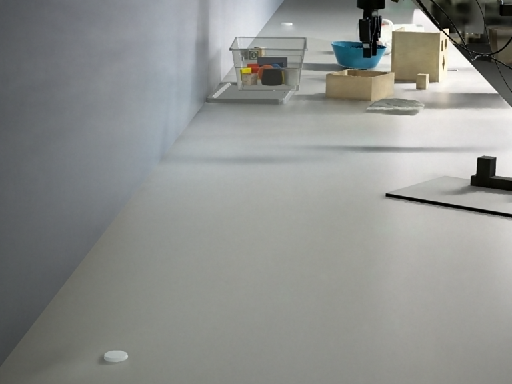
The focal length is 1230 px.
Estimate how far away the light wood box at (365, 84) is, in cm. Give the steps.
Real size ≈ 18.3 cm
Opposite edges: (326, 82), (393, 87)
Size in pixels = √((393 − 326)² + (87 − 82)²) = 67 px
Distance from the camera = focal length × real size ÷ size in pixels = 1230 × 18.3 ÷ 67 = 336.0 cm
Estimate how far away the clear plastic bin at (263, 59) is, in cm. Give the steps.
Real size ≈ 17.7 cm
Opposite edges: (234, 64), (303, 64)
Size in pixels = 303 − 234 = 69 px
Distance from the camera = focal length × real size ÷ size in pixels = 1230 × 17.7 ÷ 69 = 315.5 cm
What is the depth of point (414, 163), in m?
2.295
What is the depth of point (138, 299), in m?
1.439
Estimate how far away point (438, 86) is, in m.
3.406
